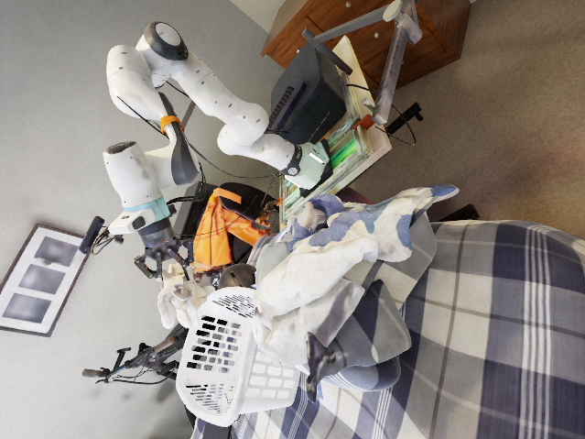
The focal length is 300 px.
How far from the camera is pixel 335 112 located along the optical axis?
1.28 meters

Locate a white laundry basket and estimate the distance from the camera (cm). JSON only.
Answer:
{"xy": [254, 374], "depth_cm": 88.5}

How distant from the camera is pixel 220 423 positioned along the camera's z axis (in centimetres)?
83.6

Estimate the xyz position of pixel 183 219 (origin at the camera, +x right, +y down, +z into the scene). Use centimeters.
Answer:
(-71.4, 0.0, 194.9)

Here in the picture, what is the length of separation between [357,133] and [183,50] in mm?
637

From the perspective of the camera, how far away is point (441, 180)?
1.67m

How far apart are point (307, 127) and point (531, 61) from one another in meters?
1.24

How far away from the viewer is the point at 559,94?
1344 mm

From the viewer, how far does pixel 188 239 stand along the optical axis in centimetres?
75.1

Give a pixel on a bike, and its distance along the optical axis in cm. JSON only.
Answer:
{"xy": [169, 347], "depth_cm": 188.1}

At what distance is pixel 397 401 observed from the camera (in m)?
0.68

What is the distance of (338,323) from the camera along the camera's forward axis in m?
0.55

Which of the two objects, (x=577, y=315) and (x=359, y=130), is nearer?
(x=577, y=315)

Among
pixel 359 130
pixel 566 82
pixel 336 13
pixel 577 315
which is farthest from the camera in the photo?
pixel 336 13

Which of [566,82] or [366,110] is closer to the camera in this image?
[366,110]

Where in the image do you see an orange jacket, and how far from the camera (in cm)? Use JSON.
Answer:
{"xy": [216, 254], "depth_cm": 190.7}

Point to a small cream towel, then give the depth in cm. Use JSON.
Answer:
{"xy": [168, 304], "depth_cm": 72.3}

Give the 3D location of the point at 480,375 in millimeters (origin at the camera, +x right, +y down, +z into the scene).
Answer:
(353, 293, 558)

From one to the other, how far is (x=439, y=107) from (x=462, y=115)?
202mm

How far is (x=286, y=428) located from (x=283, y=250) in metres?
0.69

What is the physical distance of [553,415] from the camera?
47.5 cm
